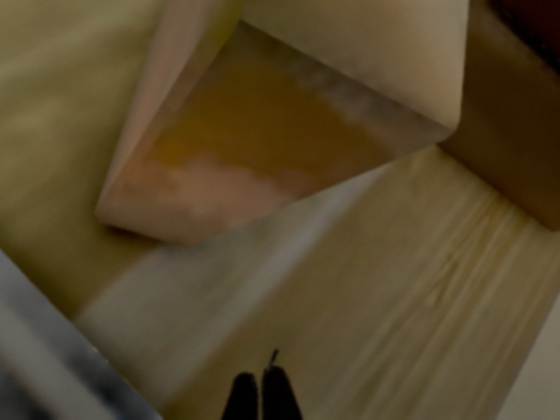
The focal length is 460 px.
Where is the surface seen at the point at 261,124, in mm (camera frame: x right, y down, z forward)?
(-3, -16, 85)

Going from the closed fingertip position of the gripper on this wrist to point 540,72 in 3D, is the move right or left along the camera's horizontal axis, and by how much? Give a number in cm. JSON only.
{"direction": "right", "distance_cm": 12.5}

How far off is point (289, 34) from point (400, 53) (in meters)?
0.019

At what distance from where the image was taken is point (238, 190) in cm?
12.2

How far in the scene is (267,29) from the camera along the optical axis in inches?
2.43

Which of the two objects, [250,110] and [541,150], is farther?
[541,150]

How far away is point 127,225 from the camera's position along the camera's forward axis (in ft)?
0.618

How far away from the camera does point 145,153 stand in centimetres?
11.1

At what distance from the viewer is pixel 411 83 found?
7.0cm

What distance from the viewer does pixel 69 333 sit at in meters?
0.156

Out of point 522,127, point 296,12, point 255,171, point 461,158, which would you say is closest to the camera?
point 296,12

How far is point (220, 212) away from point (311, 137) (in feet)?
0.210

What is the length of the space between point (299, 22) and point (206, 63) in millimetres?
16

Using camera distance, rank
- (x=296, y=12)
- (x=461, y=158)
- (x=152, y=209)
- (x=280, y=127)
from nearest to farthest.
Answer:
1. (x=296, y=12)
2. (x=280, y=127)
3. (x=152, y=209)
4. (x=461, y=158)

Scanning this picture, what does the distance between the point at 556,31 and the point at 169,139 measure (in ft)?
0.616

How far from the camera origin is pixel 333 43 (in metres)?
0.064

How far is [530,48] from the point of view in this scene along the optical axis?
0.687 feet

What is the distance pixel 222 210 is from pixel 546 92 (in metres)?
0.177

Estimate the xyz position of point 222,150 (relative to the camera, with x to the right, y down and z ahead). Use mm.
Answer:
(-13, -13, 102)

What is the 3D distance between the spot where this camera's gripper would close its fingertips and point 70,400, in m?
0.096

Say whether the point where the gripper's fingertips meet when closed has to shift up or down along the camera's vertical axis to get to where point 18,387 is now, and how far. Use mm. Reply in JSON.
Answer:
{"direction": "down", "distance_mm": 24}

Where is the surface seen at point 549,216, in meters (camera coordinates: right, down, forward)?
(0.179, 0.004, 0.307)

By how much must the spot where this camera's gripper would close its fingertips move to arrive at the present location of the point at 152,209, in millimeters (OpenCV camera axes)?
(-39, -38, 58)

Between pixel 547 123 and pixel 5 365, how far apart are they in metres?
0.265

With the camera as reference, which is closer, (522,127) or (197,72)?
(197,72)

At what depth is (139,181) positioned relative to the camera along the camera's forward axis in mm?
131

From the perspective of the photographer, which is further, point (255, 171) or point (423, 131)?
point (255, 171)
